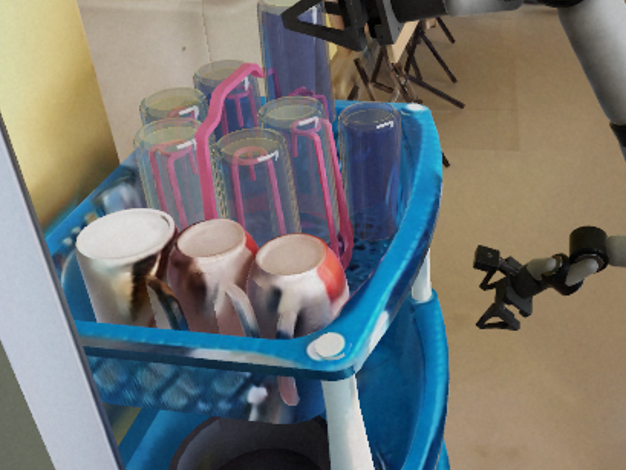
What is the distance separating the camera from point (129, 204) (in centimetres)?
74.4

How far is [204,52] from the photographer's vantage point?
0.90m

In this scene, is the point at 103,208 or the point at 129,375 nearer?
the point at 129,375

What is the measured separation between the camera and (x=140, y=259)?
0.62 m

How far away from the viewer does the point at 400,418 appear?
890 mm

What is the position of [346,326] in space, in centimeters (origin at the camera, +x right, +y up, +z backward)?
(2.4, -6.4, -53.6)

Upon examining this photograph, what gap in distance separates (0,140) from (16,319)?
97 millimetres

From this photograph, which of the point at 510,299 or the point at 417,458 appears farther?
the point at 510,299

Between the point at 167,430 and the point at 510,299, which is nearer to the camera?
the point at 167,430

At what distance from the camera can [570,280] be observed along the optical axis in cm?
122.9

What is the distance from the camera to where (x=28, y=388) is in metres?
0.45

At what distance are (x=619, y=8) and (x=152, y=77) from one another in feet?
1.82

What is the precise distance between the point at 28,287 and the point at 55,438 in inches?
3.93

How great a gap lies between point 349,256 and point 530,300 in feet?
2.20

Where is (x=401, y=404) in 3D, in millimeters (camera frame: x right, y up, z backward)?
(107, -202, -907)

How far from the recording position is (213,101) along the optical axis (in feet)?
2.21

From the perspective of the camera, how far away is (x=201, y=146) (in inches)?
25.86
